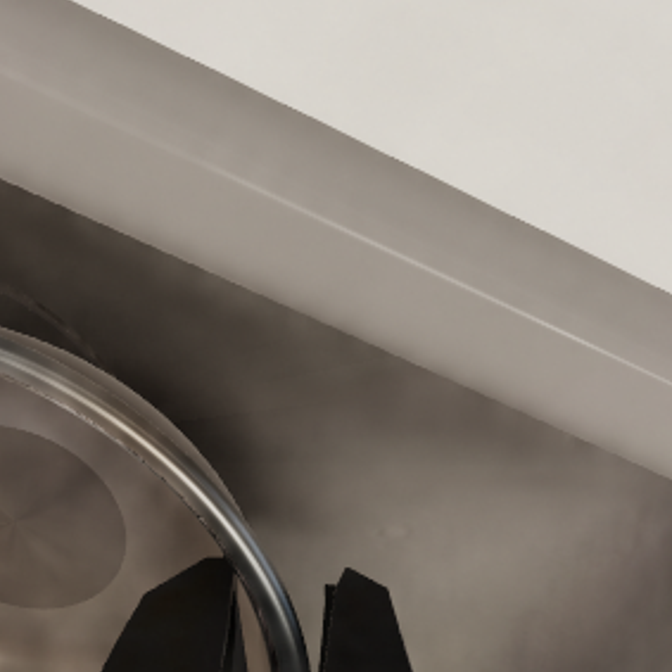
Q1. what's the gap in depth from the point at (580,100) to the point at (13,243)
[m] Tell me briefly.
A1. Close to 0.070 metres.

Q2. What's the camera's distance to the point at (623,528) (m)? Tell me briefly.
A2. Maybe 0.178 metres.

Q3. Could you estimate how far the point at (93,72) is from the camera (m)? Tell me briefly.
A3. Approximately 0.086 metres.

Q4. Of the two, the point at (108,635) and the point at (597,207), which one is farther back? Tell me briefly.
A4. It would be the point at (108,635).

